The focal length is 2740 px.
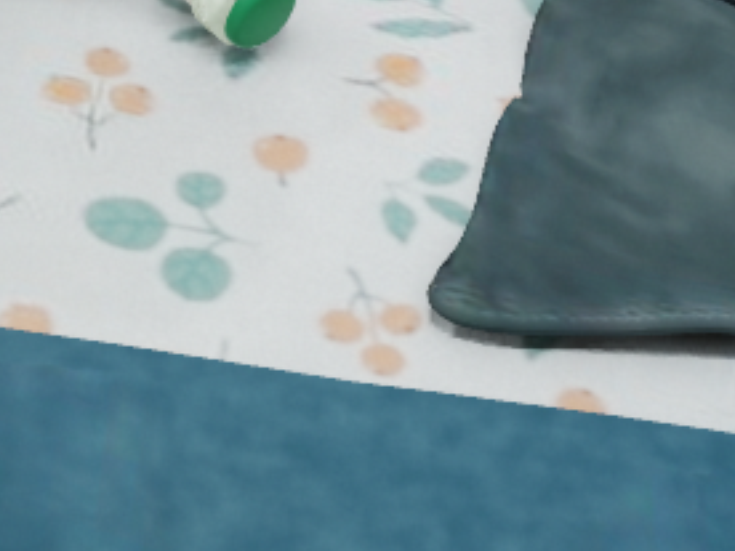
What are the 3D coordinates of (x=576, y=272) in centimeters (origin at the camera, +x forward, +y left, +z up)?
(114.5, -8.7, 0.1)

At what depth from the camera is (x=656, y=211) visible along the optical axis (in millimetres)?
1182

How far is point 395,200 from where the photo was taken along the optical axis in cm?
116.6

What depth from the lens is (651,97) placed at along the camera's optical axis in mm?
1205

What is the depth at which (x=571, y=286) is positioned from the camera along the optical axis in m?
1.138

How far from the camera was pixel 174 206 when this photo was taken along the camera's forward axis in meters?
1.142

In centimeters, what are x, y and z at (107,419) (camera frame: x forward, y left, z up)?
(106.7, 10.1, -5.6)

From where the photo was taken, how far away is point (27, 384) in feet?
3.512

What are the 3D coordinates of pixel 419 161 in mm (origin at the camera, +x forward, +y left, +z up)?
(1184, -22, 49)

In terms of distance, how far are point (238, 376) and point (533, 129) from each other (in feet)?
0.645

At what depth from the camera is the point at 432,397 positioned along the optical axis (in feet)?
3.615

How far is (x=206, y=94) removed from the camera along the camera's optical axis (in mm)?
1187

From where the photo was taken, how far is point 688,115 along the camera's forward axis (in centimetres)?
119.9
